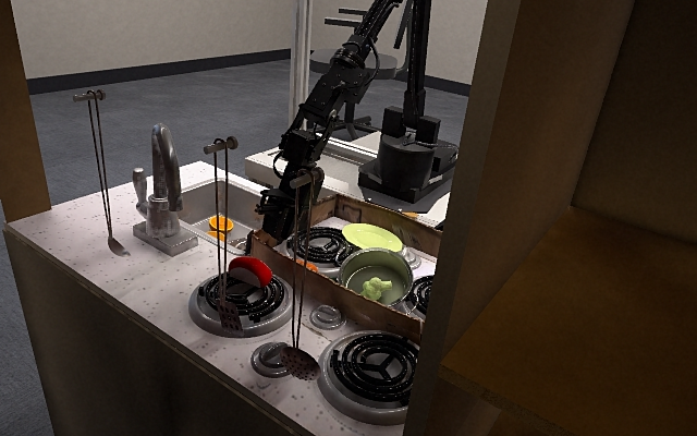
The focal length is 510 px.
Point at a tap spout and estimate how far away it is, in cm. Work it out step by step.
Position in the image: (166, 171)
Endpoints: (162, 124), (169, 210)
Apparent span = √((169 - 162)² + (210 - 124)²) = 86 px
Real span ≈ 10.7 cm
Depth = focal length · real span / apparent span = 510 · 10.7 / 86 = 63.5 cm
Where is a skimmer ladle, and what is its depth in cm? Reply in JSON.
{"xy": [307, 364], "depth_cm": 45.8}
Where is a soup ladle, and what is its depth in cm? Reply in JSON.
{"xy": [112, 243], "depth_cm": 60.4}
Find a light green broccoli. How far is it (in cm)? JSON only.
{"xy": [370, 286], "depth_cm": 62.3}
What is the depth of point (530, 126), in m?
0.34
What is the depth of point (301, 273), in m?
0.65
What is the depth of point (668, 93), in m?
0.52
